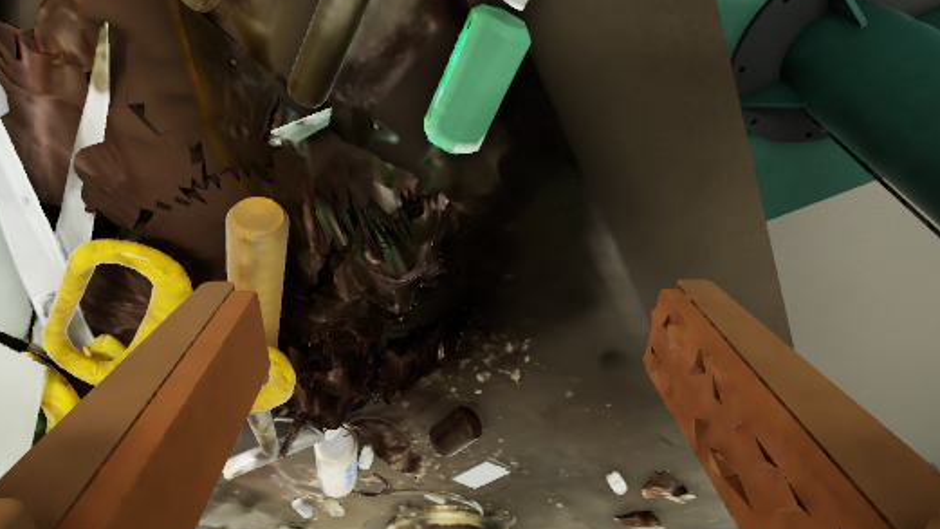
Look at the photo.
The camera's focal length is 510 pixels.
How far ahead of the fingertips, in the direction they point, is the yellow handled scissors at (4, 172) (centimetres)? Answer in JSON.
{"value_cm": 11.9}
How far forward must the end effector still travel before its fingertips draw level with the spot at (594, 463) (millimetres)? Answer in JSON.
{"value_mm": 236}
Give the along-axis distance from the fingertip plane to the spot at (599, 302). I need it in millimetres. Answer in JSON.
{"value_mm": 188}
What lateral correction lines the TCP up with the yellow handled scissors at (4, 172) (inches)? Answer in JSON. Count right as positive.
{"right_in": -6.2}
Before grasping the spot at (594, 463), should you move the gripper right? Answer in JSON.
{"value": true}
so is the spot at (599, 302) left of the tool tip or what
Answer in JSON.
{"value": false}
